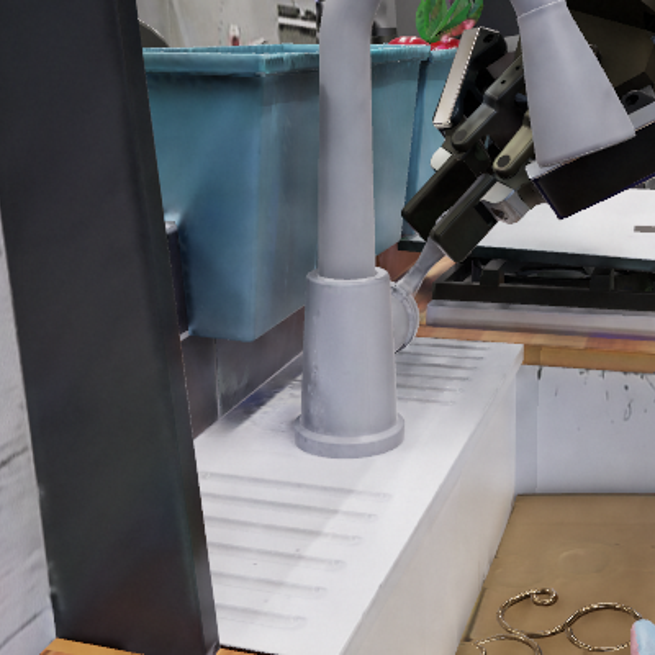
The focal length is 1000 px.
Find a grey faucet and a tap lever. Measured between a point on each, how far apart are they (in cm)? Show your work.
Grey faucet: pixel (346, 66), depth ≈ 39.5 cm
Tap lever: pixel (403, 293), depth ≈ 45.3 cm
Gap in the image plane ≈ 9.2 cm
Depth gap = 45.3 − 39.5 = 5.8 cm
Total distance = √(gap in the image plane² + depth gap²) = √(9.2² + 5.8²) = 10.9 cm
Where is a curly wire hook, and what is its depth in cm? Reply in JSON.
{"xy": [565, 627], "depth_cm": 46.0}
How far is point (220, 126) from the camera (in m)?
0.397
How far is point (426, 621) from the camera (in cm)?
39.6
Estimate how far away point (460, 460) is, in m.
0.430
